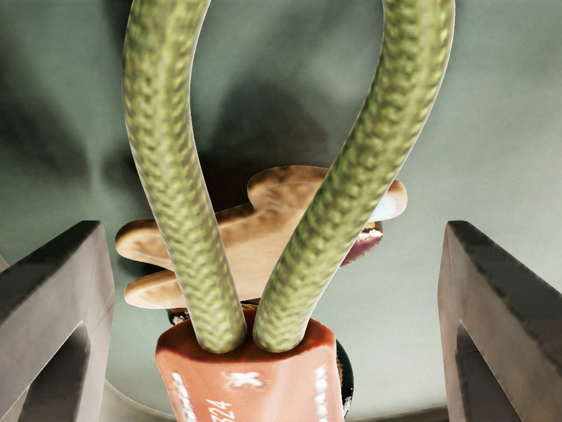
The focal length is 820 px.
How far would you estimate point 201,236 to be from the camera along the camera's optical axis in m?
0.098

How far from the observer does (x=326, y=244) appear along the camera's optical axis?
0.317 feet

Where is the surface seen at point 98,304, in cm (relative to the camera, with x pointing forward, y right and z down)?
(11.0, -2.5, 1.3)

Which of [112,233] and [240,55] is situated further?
[112,233]

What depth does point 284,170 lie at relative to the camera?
10.3cm

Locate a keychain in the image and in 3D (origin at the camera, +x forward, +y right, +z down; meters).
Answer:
(298, 236), at (0.099, 0.002, 0.003)

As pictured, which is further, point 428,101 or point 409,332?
point 409,332

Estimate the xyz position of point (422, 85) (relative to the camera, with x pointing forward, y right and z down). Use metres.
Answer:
(0.084, 0.015, -0.013)

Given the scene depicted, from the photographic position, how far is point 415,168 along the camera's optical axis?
0.428ft

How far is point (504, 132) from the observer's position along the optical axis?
12.5cm

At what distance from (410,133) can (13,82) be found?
49 mm

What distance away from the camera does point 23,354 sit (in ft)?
0.274

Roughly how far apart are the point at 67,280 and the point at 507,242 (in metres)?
0.094

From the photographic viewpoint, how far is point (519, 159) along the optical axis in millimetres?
132

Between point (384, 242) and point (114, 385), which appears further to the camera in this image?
point (114, 385)

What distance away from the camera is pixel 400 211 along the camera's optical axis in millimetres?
120

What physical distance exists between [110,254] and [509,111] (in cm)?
7.0

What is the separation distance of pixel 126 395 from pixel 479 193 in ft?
0.359
